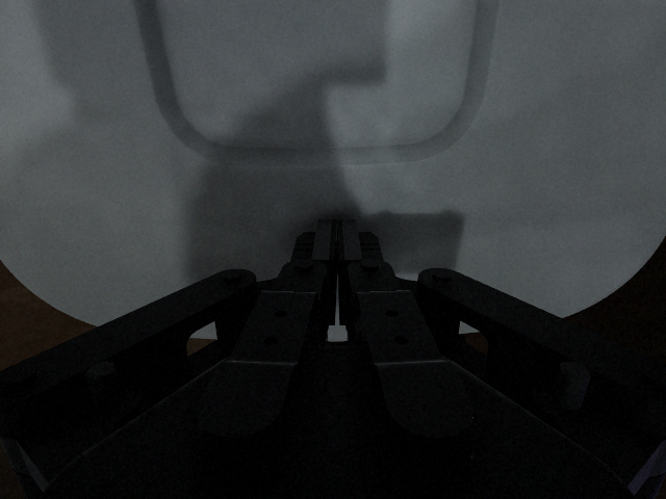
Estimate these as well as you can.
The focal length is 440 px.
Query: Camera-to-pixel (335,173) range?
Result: 14.9 centimetres
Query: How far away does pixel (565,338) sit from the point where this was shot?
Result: 8.7 centimetres
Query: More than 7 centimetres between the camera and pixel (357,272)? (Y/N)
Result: Y
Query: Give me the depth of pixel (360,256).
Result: 12.5 centimetres
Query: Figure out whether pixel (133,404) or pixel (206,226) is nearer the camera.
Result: Pixel (133,404)
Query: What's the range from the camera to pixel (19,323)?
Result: 104.0 centimetres
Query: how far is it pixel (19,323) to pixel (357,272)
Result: 120.7 centimetres
